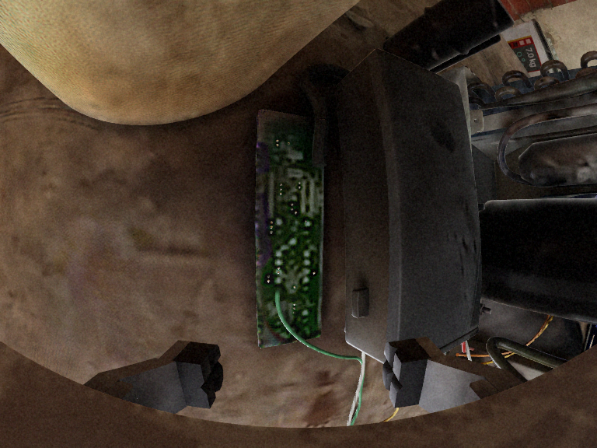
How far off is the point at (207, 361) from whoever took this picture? The camera is 72 mm from the point at (207, 361).
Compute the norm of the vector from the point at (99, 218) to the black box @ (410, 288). Best guess: 160 mm.
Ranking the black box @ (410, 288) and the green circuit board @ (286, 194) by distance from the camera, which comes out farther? I'd go with the green circuit board.
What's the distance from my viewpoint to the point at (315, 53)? Close to 161 mm.
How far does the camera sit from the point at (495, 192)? That's 273 mm.
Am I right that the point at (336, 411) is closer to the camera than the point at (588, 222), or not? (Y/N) N
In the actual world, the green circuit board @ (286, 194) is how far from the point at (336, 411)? Around 181 mm, point to point.
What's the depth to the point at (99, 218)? The depth is 110 mm.
